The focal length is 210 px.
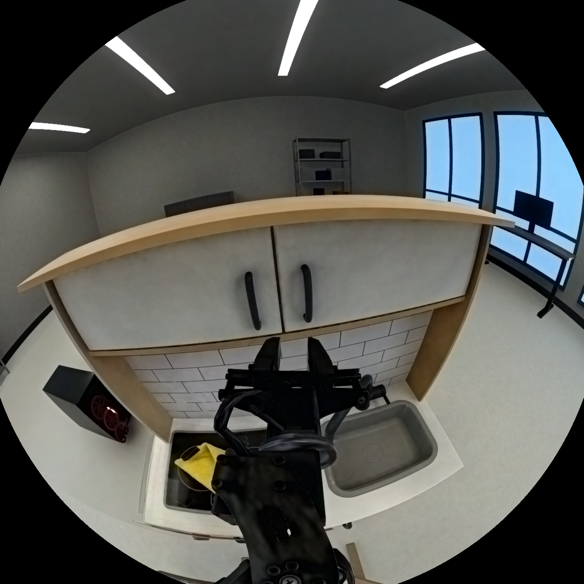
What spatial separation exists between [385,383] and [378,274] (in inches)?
14.18

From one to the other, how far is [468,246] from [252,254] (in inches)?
11.25

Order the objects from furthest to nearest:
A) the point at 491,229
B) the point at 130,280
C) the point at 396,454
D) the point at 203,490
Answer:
1. the point at 396,454
2. the point at 203,490
3. the point at 491,229
4. the point at 130,280

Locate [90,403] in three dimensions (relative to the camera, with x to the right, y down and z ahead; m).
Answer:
(-0.937, 0.515, 0.576)

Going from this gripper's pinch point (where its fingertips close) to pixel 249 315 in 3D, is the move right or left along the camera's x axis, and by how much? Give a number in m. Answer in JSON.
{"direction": "left", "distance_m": 0.045}

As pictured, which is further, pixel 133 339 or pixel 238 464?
pixel 133 339

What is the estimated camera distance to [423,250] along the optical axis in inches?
8.47

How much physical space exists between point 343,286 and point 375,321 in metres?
0.076

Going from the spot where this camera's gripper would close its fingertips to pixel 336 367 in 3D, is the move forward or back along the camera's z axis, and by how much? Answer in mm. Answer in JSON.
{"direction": "back", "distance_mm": 38}

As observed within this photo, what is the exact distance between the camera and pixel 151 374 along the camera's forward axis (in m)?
0.324

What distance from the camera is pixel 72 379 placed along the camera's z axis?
0.602 m

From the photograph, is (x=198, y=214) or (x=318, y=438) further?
(x=198, y=214)

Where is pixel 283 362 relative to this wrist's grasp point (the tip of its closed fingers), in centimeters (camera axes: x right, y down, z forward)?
(-1.6, 7.1, 16.3)

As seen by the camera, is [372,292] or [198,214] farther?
[372,292]

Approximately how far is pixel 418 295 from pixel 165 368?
1.381 ft

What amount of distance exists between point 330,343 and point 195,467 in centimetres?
37.0

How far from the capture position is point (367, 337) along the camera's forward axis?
35.5 cm

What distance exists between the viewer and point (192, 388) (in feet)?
1.165

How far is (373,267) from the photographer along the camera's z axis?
21.5 centimetres

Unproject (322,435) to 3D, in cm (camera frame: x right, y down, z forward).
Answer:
(6.4, 29.8, 37.4)

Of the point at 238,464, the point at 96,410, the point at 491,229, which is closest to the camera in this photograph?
the point at 238,464

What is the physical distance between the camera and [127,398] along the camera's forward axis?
27.4 cm

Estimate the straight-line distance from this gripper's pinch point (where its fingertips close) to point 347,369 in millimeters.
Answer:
56

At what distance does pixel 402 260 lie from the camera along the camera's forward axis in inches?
8.53

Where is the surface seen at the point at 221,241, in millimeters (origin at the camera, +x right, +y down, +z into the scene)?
(-62, -45, 177)

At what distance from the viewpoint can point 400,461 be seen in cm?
33.0

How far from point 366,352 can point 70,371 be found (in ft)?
4.552
